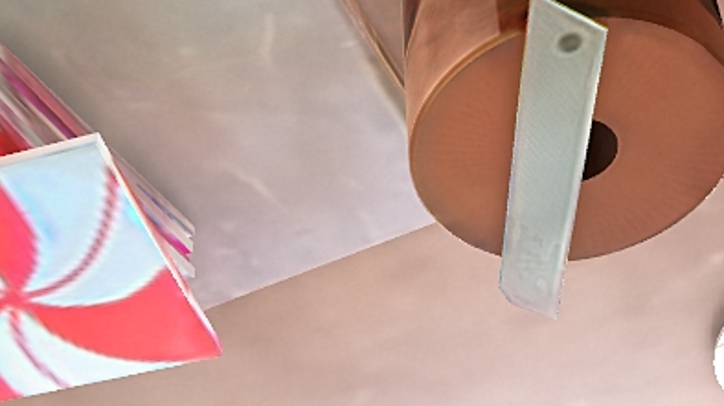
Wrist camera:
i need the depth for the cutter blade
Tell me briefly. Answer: The distance between the lens and the cutter blade is 33.9 cm.
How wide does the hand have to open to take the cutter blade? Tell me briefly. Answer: The width across the cutter blade works out to 1.8 cm.
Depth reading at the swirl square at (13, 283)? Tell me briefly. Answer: The depth of the swirl square at (13, 283) is 40.4 cm.
